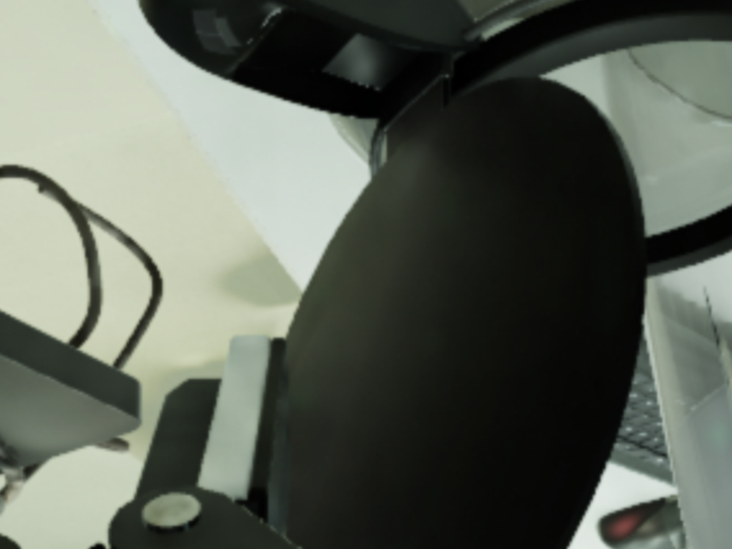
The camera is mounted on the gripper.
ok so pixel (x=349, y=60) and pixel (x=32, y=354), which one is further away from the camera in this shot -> pixel (x=32, y=354)
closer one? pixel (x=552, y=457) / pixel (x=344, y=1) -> pixel (x=552, y=457)
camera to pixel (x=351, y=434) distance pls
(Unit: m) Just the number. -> 0.233
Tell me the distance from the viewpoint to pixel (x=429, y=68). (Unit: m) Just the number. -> 0.261
